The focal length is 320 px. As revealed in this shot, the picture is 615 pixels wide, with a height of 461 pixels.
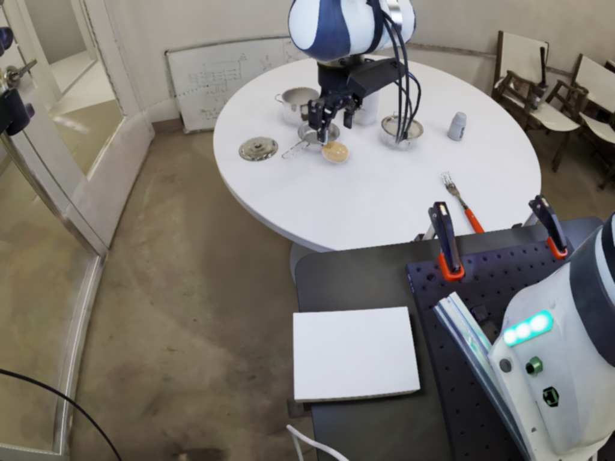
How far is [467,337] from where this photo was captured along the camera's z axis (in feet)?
0.97

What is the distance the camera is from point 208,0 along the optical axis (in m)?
1.36

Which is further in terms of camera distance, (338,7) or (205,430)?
(205,430)

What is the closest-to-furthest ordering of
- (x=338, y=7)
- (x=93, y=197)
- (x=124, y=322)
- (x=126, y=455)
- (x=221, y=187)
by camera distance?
1. (x=338, y=7)
2. (x=126, y=455)
3. (x=124, y=322)
4. (x=93, y=197)
5. (x=221, y=187)

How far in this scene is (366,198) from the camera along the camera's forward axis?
24.41 inches

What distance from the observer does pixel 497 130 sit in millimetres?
778

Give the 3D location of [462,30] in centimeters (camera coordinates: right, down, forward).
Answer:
(95.8, -123.6, 152.1)

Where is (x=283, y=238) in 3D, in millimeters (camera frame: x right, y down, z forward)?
(-113, 38, 1470)

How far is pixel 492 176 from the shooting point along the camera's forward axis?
0.66m

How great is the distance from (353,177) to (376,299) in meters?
0.35

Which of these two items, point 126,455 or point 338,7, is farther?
point 126,455

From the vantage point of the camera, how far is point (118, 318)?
4.016 ft

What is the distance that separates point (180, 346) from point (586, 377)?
4.228 feet

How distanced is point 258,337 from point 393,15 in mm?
1143

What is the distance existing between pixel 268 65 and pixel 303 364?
5.982ft

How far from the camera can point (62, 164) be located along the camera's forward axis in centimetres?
107.9

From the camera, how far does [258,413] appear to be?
39.57 inches
